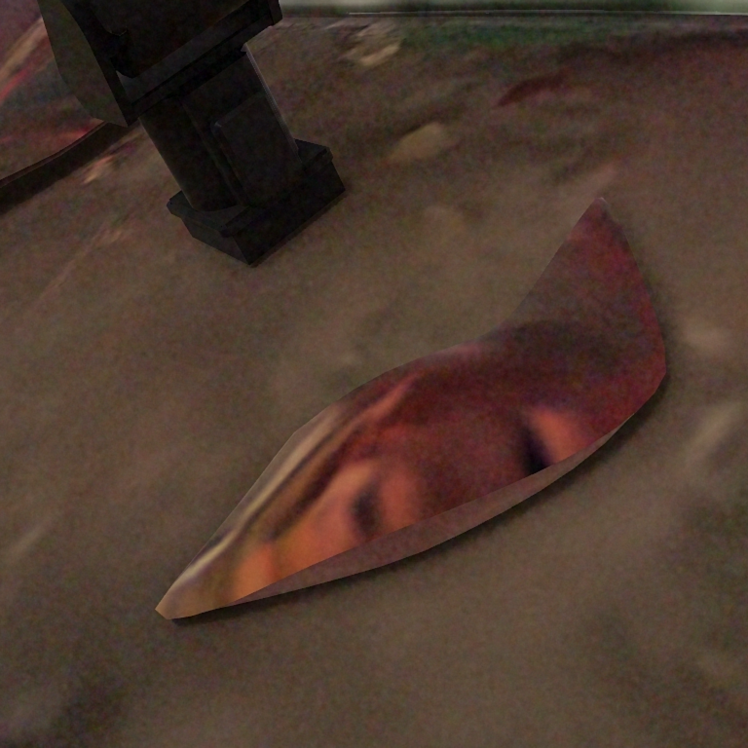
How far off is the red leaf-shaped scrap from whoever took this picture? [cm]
22.8 centimetres
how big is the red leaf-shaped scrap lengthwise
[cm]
15.0 centimetres
